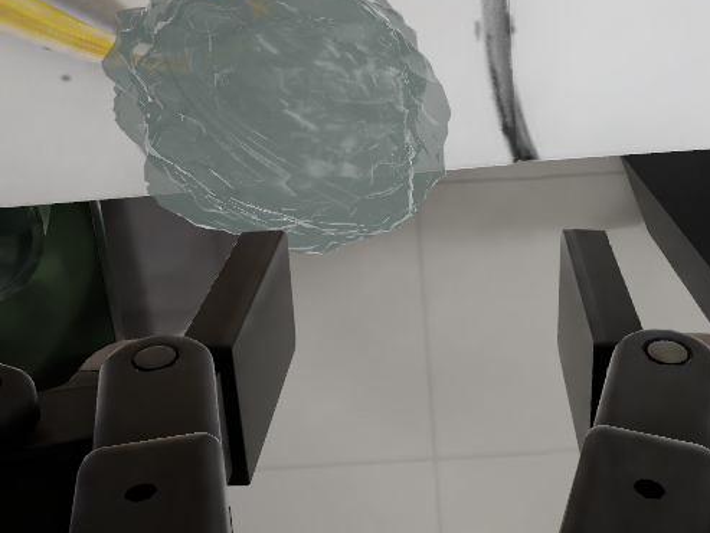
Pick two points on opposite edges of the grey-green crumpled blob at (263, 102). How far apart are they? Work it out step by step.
Real size ≈ 11.1 cm
Opposite edges: (145, 157), (415, 33)
Size in pixels = √((415 − 145)² + (157 − 33)²) = 297 px
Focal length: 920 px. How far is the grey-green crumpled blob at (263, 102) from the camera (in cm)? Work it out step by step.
Depth = focal length × real size / size in pixels = 920 × 11.1 / 297 = 34.4 cm
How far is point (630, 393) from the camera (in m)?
0.095
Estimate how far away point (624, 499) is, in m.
0.074
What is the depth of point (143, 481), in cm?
7.6
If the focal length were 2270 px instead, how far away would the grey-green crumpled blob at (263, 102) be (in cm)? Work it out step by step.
Depth = focal length × real size / size in pixels = 2270 × 11.1 / 297 = 84.8 cm
